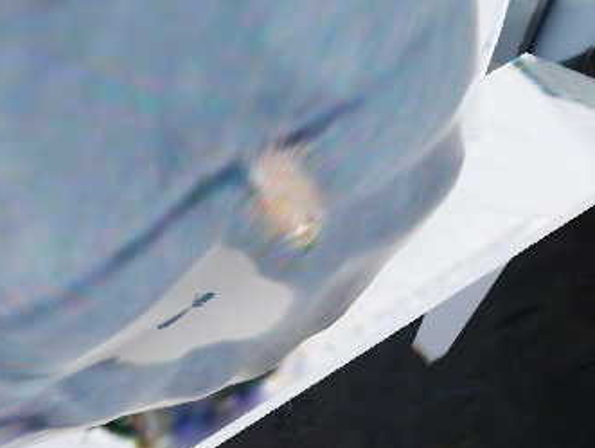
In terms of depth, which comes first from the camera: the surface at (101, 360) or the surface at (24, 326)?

surface at (24, 326)

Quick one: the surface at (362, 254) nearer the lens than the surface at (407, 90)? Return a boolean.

False

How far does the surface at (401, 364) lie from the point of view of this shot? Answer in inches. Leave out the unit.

30.8

